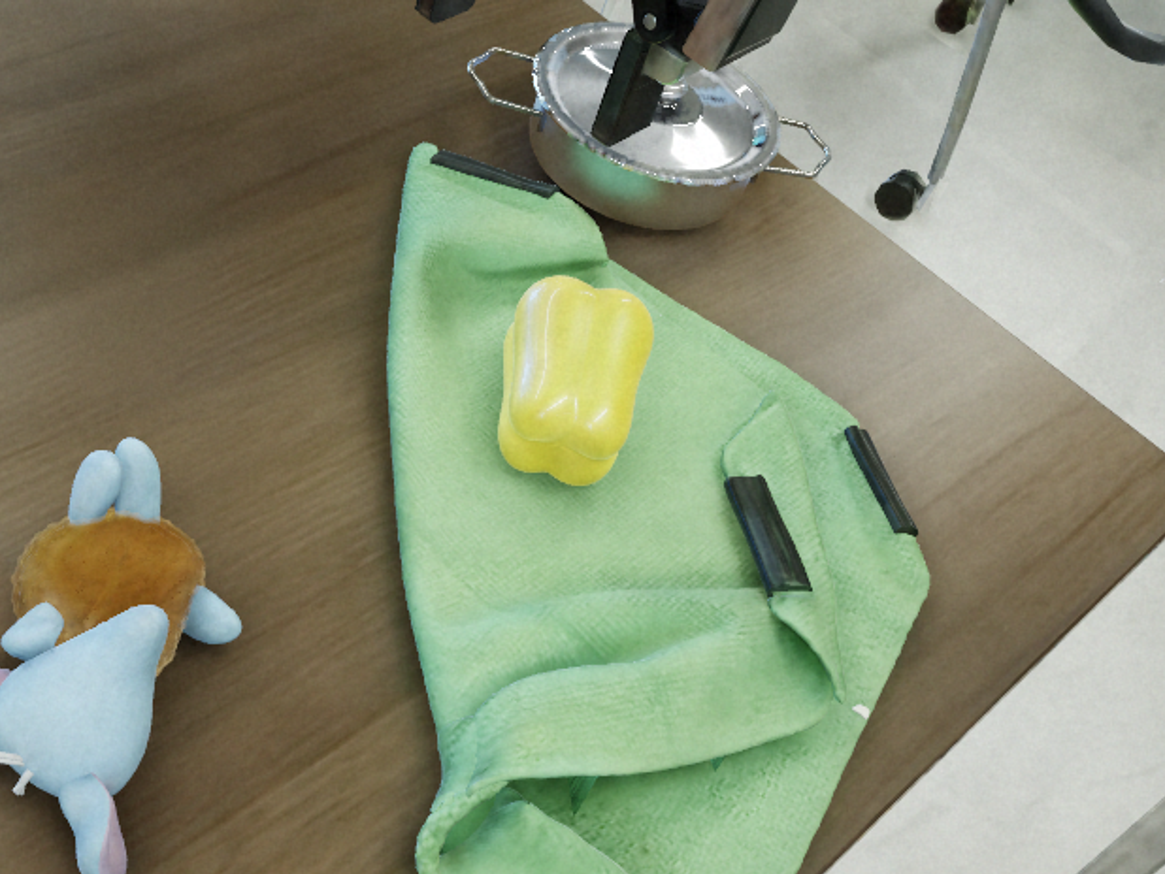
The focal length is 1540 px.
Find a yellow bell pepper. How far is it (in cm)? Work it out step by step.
Position in the image: (560, 430)
Opposite edges: (543, 472), (593, 288)
Apparent span = sqrt((593 - 543)^2 + (472 - 288)^2) = 191 px
Actual span: about 5.9 cm
Depth = focal length * actual span / apparent span = 1540 * 5.9 / 191 = 47.6 cm
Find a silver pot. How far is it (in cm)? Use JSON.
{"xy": [660, 196], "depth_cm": 57.0}
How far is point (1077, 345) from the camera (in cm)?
181.5
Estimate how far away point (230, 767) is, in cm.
39.6
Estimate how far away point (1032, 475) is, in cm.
54.6
